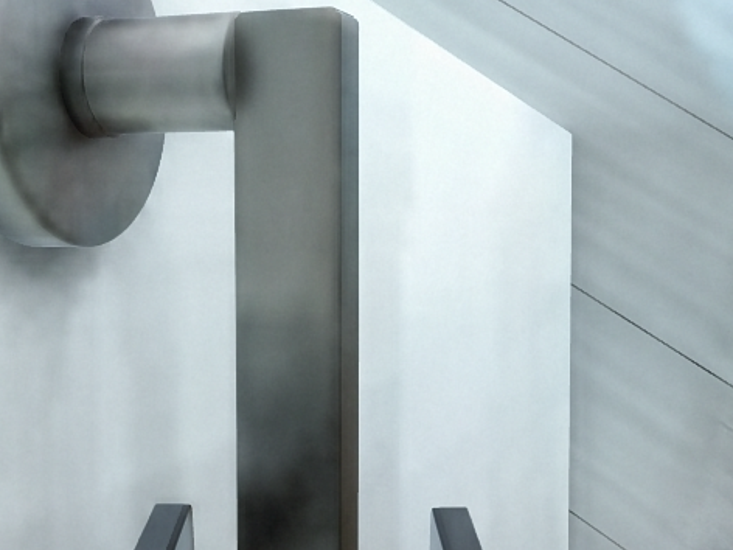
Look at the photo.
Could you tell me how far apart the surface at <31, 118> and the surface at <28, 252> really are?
0.032m
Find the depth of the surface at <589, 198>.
1.122m
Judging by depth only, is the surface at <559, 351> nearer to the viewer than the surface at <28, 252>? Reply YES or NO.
NO
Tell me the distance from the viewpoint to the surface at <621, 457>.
1.121m
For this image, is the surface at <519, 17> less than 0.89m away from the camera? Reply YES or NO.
NO
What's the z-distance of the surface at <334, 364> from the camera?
0.196m
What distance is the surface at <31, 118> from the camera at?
0.193m
